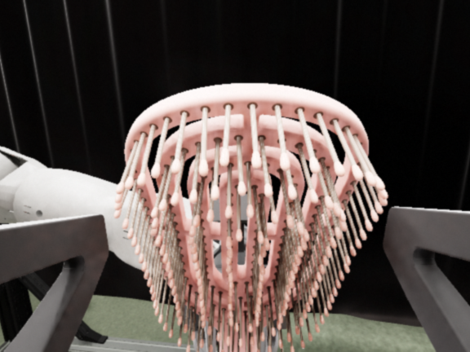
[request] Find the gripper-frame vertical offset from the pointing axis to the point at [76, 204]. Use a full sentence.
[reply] In the gripper frame, the vertical correction needed to align with the point at [76, 204] is 11.4 centimeters down.
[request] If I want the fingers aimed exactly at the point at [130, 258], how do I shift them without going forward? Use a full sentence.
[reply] The lateral and vertical move bringing the gripper in line with the point at [130, 258] is 14.2 centimeters left and 18.2 centimeters down.
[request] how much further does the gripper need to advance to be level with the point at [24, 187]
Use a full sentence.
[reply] The point at [24, 187] lies ahead of the gripper tips, along the gripper axis, by 30.7 centimeters.
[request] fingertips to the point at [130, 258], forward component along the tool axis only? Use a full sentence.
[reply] Along the gripper's pointing direction, the point at [130, 258] lies ahead of the fingertips by 25.7 centimeters.
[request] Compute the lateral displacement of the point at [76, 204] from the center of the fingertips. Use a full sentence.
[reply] To be in line with the point at [76, 204], the fingertips should slide 21.8 centimeters left.
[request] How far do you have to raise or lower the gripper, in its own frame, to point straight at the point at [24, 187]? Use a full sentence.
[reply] The up/down move of the end effector in its own frame that lines it up with the point at [24, 187] is 9.9 centimeters down.
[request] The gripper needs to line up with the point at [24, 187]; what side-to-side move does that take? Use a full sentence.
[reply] Centering the tool tip on the point at [24, 187] calls for a sideways translation of 30.0 centimeters left.
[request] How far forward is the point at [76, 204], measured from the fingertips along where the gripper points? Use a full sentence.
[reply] To be level with the point at [76, 204], the gripper must still advance 28.5 centimeters.
